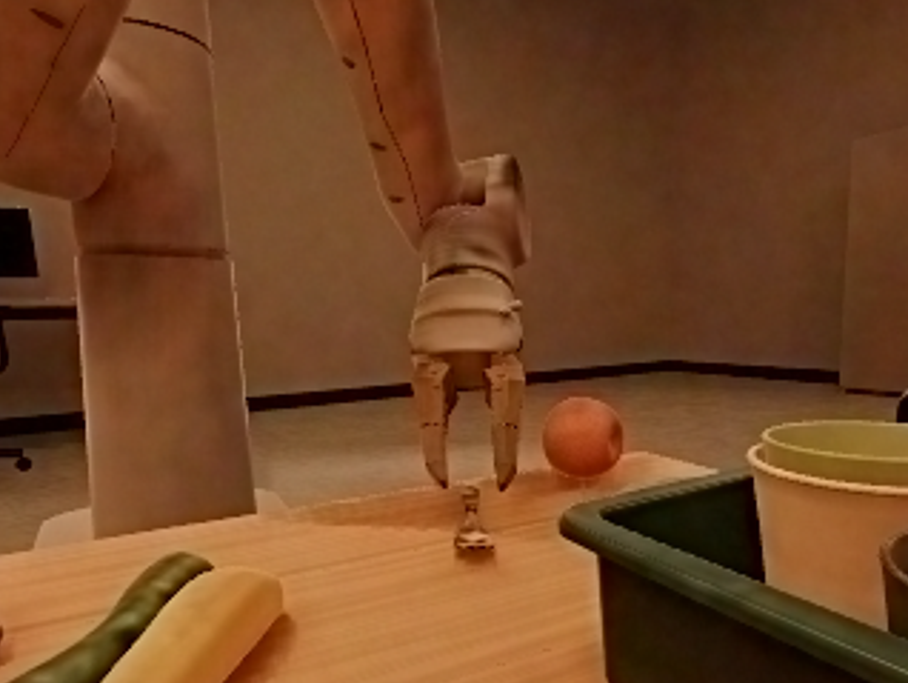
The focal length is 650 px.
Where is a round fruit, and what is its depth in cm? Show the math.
Pixel: (575, 452)
Opposite edges: (582, 397), (582, 479)
Span in the image = 479 - 397 = 82 px
Physical span ≈ 7.2 cm
Distance = focal length · physical span / span in the image = 650 · 7.2 / 82 = 57.1 cm
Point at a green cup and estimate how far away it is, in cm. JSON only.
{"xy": [829, 458], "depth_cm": 22.7}
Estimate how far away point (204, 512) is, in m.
0.717
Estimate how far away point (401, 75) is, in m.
0.470
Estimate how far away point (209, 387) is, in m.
0.708
